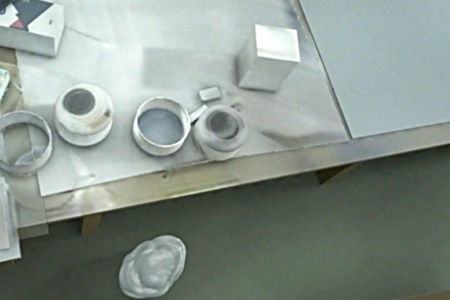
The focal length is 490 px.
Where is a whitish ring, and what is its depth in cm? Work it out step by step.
Position in the image: (6, 166)
Edges: (19, 110), (19, 173)
Span in the image = 173 - 110 = 63 px
Real span: about 15.5 cm
Distance = focal length * real span / span in the image = 490 * 15.5 / 63 = 120.6 cm
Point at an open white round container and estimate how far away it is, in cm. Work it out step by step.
Position in the image: (170, 129)
Edges: (147, 152), (173, 100)
Span in the image = sqrt((173 - 147)^2 + (152 - 100)^2) = 58 px
Real span: about 15.7 cm
Distance = focal length * real span / span in the image = 490 * 15.7 / 58 = 132.6 cm
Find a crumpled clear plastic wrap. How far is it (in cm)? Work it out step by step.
Position in the image: (140, 267)
Edges: (128, 295), (176, 237)
Span in the image = sqrt((176 - 128)^2 + (295 - 237)^2) = 75 px
Real span: about 21.9 cm
Distance = focal length * real span / span in the image = 490 * 21.9 / 75 = 143.1 cm
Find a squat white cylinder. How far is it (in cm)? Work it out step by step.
Position in the image: (83, 111)
Edges: (54, 109), (113, 109)
Span in the image = 113 - 54 = 59 px
Real span: about 14.1 cm
Distance = focal length * real span / span in the image = 490 * 14.1 / 59 = 117.1 cm
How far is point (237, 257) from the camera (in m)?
1.666
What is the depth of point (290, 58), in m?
1.383
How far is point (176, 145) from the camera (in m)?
1.291
